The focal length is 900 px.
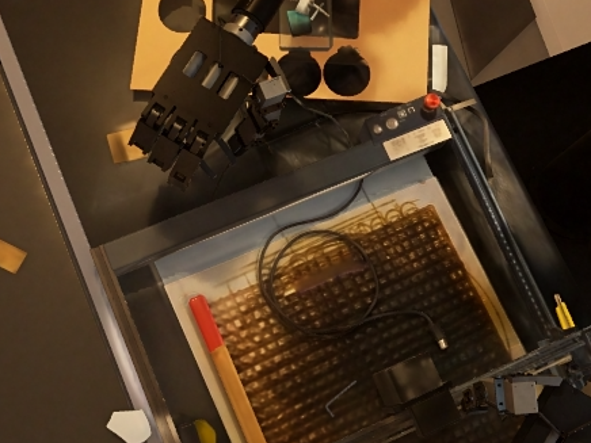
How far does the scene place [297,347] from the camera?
4.204 feet

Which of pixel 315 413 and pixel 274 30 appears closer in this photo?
pixel 315 413

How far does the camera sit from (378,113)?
1.374 m

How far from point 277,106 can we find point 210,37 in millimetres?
121

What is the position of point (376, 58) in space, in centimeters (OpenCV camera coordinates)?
(12.3, -24.8, 135.4)

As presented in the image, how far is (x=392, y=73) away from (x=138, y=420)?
0.624m

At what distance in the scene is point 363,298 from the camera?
1.306 metres

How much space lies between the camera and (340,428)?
1261mm

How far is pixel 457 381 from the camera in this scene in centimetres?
129.0

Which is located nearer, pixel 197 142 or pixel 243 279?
pixel 197 142

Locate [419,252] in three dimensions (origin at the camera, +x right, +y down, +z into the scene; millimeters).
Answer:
(184, 46, 1328)

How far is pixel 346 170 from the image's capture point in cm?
129.2

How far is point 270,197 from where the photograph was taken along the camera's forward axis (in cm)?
127.3

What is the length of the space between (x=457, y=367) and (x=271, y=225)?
33.9 cm

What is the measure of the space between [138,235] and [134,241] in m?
0.011

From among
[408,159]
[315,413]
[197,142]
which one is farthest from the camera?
[408,159]

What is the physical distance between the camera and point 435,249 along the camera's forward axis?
1.331 m
